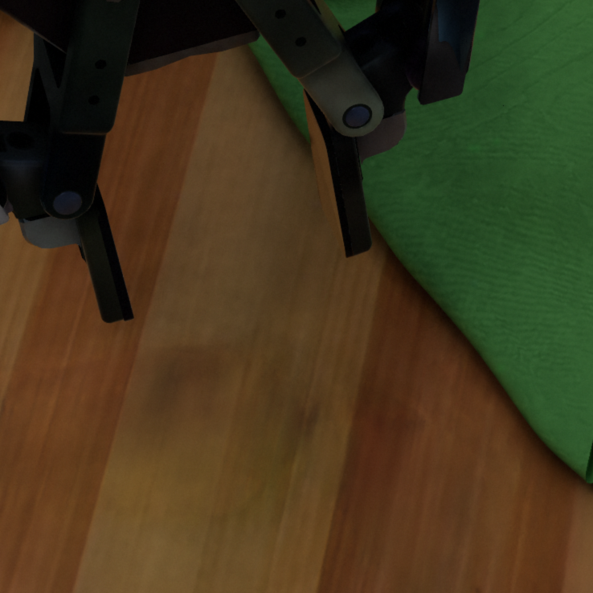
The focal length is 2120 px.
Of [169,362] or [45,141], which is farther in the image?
[169,362]

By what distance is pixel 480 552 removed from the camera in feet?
1.753

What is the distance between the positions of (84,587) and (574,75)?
0.662 feet

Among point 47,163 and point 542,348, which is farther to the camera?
point 542,348

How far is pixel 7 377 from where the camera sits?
1.831 feet

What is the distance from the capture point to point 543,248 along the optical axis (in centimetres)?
57.5

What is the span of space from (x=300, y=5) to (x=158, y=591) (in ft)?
0.541

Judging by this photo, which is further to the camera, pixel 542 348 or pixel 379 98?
pixel 542 348

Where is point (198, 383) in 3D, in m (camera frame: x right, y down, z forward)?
(-0.026, 0.023, 0.558)

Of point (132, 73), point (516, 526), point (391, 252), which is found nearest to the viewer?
point (132, 73)

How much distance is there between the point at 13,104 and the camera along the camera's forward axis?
0.602 meters

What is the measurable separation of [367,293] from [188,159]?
66 mm

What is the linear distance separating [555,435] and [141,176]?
13.8 centimetres

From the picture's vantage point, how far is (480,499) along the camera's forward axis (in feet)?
1.777

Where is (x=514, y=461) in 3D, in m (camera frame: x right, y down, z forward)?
(0.056, 0.043, 0.547)

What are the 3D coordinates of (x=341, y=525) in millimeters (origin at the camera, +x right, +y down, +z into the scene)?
(11, 58, 537)

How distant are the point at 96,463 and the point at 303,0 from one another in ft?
0.521

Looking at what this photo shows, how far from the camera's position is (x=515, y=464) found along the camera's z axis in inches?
21.52

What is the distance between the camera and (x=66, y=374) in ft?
1.833

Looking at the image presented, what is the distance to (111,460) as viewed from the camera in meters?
0.546

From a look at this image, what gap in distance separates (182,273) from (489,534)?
0.110 meters

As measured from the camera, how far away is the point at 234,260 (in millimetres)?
577

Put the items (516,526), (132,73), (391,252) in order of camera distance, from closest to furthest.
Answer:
(132,73) < (516,526) < (391,252)
